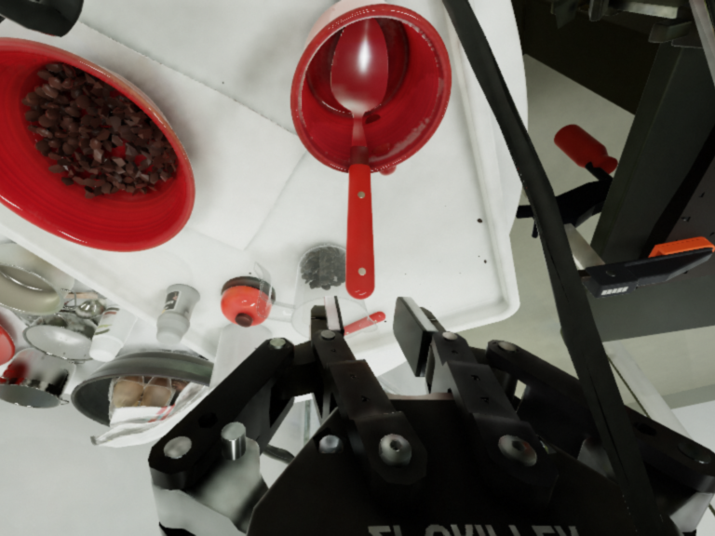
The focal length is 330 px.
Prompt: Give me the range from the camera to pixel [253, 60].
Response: Measured from the camera, pixel [253, 60] is 0.235 m away.

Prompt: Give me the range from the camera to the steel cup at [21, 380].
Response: Measured from the camera, the steel cup at [21, 380] is 0.430 m away.

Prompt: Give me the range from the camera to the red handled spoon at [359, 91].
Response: Measured from the camera, the red handled spoon at [359, 91] is 0.239 m away.

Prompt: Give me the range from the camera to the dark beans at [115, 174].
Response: Measured from the camera, the dark beans at [115, 174] is 0.264 m away.

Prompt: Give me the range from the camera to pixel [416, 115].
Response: Measured from the camera, pixel [416, 115] is 0.227 m away.

